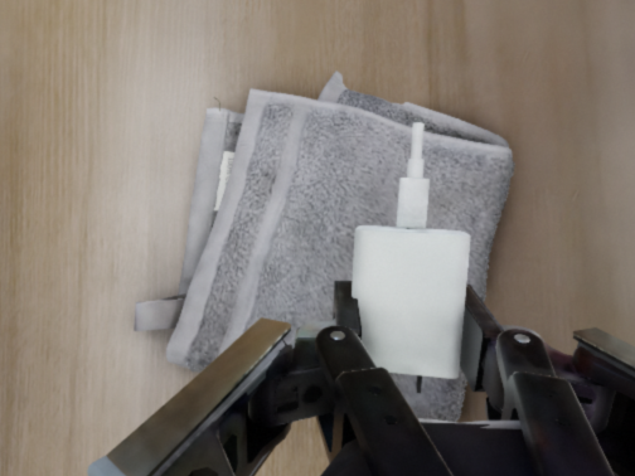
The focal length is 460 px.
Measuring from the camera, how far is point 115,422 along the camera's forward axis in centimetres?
27.5

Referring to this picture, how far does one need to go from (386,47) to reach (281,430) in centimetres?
25.4

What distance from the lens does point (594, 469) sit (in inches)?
3.03

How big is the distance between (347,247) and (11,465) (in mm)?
236

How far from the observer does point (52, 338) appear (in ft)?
0.912

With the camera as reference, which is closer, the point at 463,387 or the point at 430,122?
the point at 463,387

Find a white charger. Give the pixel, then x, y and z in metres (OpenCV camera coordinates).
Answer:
[392,304], at (0.025, 0.022, 0.150)

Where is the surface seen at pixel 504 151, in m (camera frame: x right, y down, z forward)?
(0.109, -0.050, 0.267)

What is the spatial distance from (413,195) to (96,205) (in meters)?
0.213

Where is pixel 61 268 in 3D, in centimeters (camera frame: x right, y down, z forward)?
(-15.6, 1.9, 28.1)

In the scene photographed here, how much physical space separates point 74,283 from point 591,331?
27.2 centimetres

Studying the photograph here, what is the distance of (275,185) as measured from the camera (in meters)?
0.274

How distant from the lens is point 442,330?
14.8 cm

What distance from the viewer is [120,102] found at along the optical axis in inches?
11.44

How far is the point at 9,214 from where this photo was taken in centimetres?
28.3

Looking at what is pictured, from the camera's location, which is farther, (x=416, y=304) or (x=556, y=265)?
(x=556, y=265)

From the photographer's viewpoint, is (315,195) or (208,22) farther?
(208,22)

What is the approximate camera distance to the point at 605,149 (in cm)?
29.6
